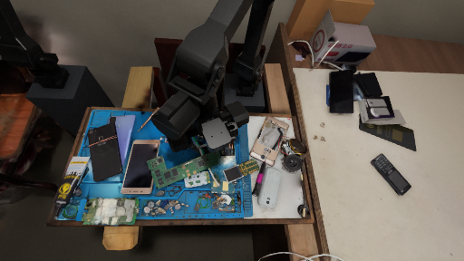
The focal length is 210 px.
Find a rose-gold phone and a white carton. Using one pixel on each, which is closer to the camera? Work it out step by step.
Rose-gold phone: at (143, 151), depth ≈ 58.8 cm
White carton: at (361, 41), depth ≈ 74.9 cm
Compare the depths: 58.8 < 74.9
Closer to the camera: rose-gold phone
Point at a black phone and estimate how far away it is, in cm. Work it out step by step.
Position in the image: (105, 169)
Edges: (90, 154), (119, 149)
Size in the image = sqrt((119 - 90)^2 + (154 - 149)^2) = 29 px
Physical size ≈ 7.6 cm
Depth = focal length * physical size / size in the image = 210 * 7.6 / 29 = 55.0 cm
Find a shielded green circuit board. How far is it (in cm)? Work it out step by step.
Position in the image: (112, 209)
Edges: (83, 212), (138, 212)
Size in the image = 138 - 83 = 55 px
Physical size ≈ 12.9 cm
Depth = focal length * physical size / size in the image = 210 * 12.9 / 55 = 49.3 cm
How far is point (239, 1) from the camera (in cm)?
32.4
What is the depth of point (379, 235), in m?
0.572
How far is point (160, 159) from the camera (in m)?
0.572
